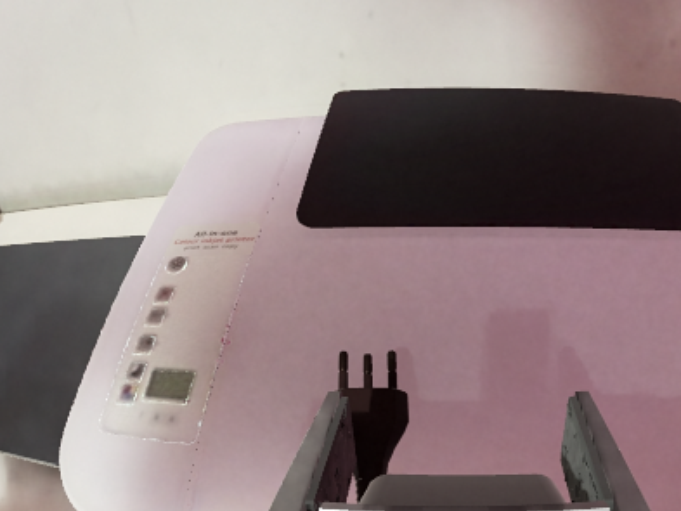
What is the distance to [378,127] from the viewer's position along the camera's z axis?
1.087 ft

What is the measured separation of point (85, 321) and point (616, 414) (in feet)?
1.444

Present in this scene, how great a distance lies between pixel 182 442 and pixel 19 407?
294 millimetres

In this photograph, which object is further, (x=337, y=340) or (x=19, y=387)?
(x=19, y=387)

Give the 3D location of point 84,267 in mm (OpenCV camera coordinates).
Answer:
(-268, 8, 498)

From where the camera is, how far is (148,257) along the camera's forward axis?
292mm

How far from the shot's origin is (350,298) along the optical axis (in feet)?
0.801

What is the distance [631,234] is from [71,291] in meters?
0.487

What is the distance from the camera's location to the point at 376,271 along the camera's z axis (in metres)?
0.253

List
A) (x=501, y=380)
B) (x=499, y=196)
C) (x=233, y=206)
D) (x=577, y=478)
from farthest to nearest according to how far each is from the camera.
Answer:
(x=233, y=206) > (x=499, y=196) > (x=501, y=380) > (x=577, y=478)

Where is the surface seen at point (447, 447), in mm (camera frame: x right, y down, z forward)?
(39, 73, 186)

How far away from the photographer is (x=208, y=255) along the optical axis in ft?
0.926

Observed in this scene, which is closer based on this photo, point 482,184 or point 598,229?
point 598,229

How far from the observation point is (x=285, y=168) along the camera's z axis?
32.5 cm

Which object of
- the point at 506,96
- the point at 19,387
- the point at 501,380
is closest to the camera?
the point at 501,380

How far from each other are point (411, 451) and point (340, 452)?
6.9 cm

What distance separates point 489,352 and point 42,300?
0.460 m

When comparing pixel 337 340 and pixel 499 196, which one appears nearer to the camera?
pixel 337 340

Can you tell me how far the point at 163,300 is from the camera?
0.265 meters

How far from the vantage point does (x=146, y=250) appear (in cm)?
29.6

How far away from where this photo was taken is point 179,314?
0.257 m

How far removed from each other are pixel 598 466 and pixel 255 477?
13.7 cm

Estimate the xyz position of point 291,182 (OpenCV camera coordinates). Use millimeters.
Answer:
(-30, -44, 313)
